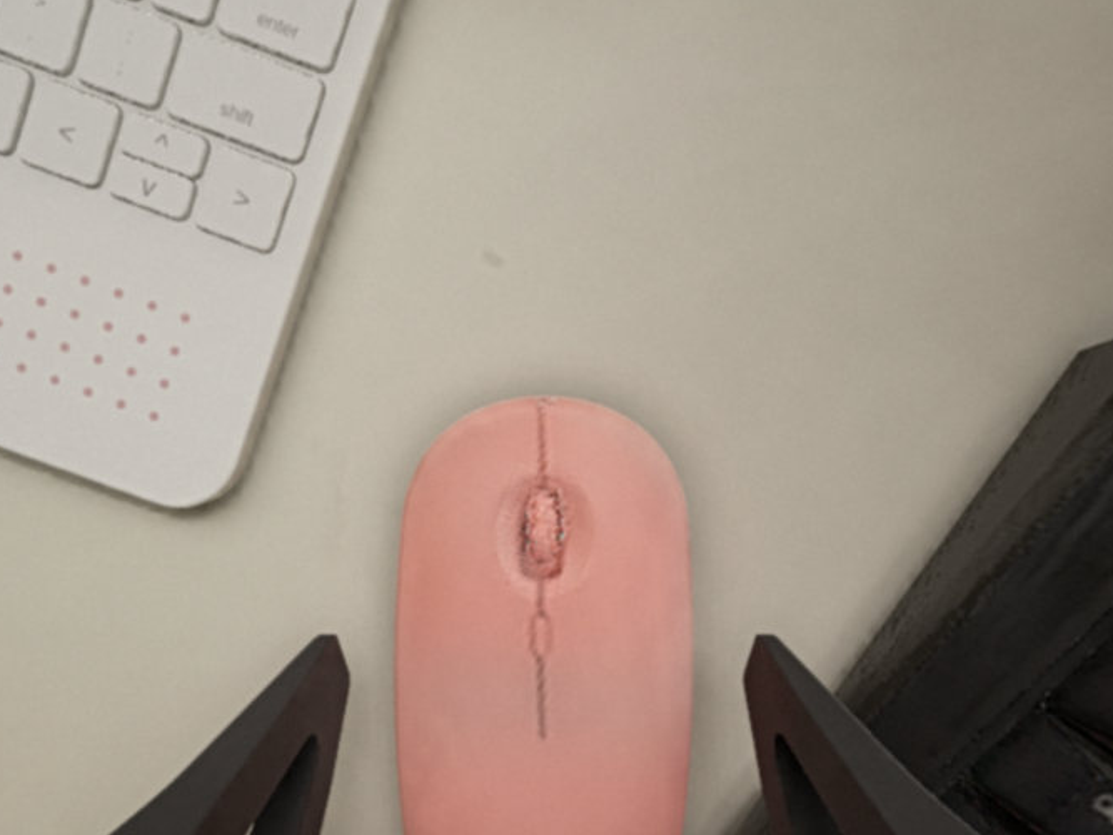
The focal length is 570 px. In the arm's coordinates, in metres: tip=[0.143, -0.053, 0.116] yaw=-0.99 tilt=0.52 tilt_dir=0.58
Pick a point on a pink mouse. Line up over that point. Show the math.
Pink mouse: at (543, 511)
Going straight down, the gripper lands at: (547, 606)
Error right in the picture ≈ -0.001 m
Error up in the picture ≈ 0.026 m
Picture right, in the arm's axes = (cos(yaw), sin(yaw)) = (cos(-0.99), sin(-0.99)) = (0.549, -0.836)
Picture up, in the arm's axes = (-sin(yaw), cos(yaw)) = (0.836, 0.549)
Move = error right × picture right + error up × picture up = -0.001 × (0.549, -0.836) + 0.026 × (0.836, 0.549) = (0.021, 0.015) m
Goal = tip + move = (0.143, -0.053) + (0.021, 0.015) = (0.164, -0.038) m
Length of the move = √(0.021² + 0.015²) = 0.026 m
Lined up already (within 0.02 m)? 0.026 ≥ 0.02, so no
